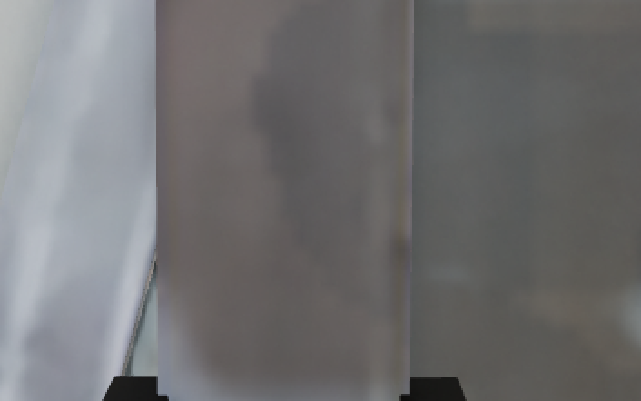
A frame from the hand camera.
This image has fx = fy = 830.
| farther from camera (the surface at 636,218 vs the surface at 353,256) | surface at 636,218 |
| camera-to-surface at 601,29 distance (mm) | 151 |
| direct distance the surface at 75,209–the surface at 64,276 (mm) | 13 |
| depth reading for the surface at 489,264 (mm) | 158 |
